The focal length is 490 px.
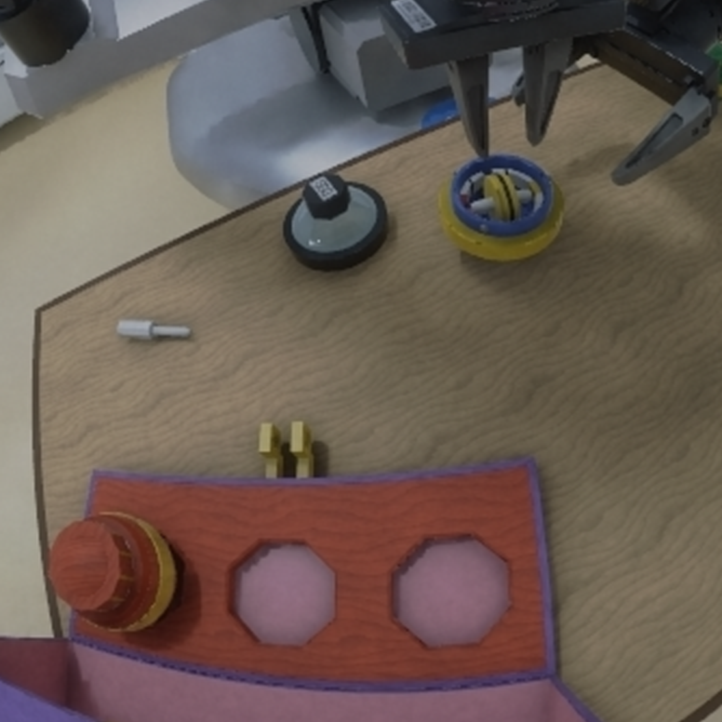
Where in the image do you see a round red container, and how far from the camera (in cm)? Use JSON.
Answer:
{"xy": [135, 610], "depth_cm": 19.9}

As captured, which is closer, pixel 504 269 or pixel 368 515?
pixel 368 515

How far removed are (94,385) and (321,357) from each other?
0.173m

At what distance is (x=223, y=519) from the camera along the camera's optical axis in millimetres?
251

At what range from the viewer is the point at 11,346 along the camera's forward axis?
2.514 ft

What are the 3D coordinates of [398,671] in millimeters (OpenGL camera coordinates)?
(19, -147, -201)

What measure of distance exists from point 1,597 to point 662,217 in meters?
0.904

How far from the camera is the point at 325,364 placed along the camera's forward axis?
0.302m

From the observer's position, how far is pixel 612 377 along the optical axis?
0.855 feet

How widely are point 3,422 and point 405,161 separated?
77.1cm

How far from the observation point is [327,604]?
23.1 cm

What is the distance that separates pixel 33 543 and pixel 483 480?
2.179ft

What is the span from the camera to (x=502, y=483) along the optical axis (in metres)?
0.234

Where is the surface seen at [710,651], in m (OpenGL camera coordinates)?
(0.174, -0.160, -0.181)

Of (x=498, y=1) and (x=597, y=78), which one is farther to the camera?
(x=597, y=78)

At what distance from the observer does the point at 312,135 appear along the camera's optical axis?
1.514 feet

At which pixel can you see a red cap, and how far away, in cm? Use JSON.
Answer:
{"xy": [94, 558], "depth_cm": 19.6}

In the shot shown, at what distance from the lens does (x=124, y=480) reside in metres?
0.270

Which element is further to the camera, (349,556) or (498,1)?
(349,556)
